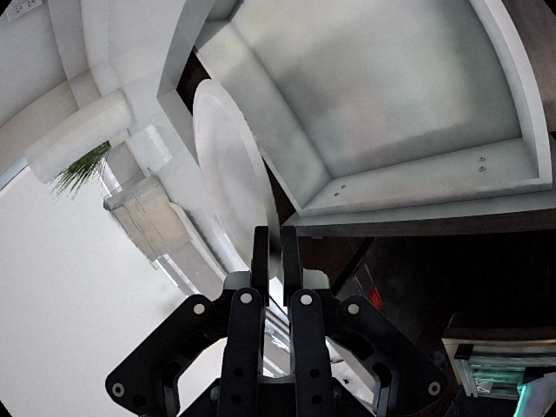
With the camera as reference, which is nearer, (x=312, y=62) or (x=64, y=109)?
(x=312, y=62)

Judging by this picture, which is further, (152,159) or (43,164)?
(152,159)

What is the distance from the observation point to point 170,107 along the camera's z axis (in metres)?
0.316

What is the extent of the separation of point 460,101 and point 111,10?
1.807ft

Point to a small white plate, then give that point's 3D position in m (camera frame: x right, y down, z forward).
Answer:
(215,106), at (-0.045, -0.072, 0.150)

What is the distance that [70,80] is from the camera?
0.596 metres

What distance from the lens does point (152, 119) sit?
0.367 meters

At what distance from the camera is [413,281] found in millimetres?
702

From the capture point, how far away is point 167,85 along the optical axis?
0.945ft

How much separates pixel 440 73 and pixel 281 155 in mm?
237

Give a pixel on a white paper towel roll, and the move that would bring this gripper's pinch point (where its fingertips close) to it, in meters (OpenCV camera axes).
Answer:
[70, 144], offset (-0.458, -0.158, 0.230)

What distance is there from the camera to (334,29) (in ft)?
0.710

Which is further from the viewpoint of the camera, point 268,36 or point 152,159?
point 152,159

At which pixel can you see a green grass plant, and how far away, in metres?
[94,156], 0.516 metres

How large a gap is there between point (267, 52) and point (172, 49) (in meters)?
0.150

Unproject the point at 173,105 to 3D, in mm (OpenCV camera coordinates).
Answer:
(-166, -163, 319)

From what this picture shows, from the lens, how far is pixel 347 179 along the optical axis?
0.344 metres

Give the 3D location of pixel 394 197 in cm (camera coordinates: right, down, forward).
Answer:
(11.8, -1.1, 21.5)

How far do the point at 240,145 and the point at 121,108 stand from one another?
47.7 cm

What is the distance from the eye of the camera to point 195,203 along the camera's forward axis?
1.547 feet
